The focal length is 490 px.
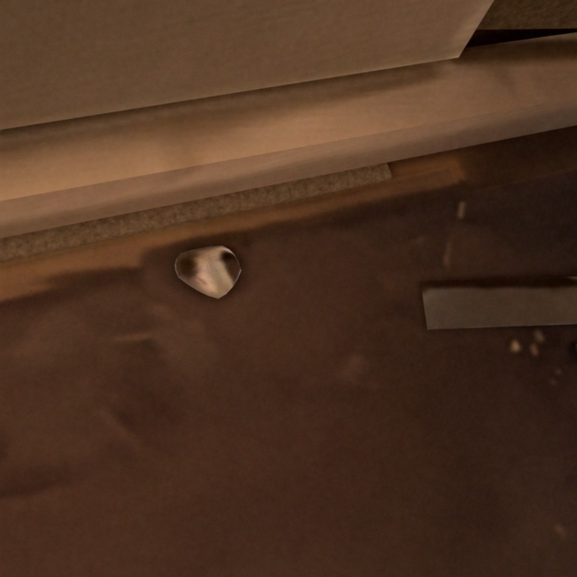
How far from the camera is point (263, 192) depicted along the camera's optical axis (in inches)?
10.48

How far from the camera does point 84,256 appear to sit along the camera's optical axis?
0.807 feet

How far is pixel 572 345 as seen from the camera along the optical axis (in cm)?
27.9

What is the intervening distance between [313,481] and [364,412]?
0.043 meters

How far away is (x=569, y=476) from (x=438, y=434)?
2.99 inches

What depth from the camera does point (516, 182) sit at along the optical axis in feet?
0.990

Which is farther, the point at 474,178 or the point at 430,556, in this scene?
the point at 474,178

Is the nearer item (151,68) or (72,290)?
(151,68)

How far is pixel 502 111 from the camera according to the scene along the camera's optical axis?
0.214 metres

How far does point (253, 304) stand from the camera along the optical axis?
0.833ft

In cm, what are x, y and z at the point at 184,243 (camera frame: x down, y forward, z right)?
(-2.4, 25.6, -5.5)

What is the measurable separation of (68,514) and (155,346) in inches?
3.23

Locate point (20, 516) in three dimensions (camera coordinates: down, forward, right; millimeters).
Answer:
(100, 213, -117)

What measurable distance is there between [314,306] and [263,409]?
2.36 inches

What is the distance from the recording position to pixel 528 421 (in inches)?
10.36

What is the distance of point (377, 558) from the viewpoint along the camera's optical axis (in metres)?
0.233

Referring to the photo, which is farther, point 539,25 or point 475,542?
point 475,542
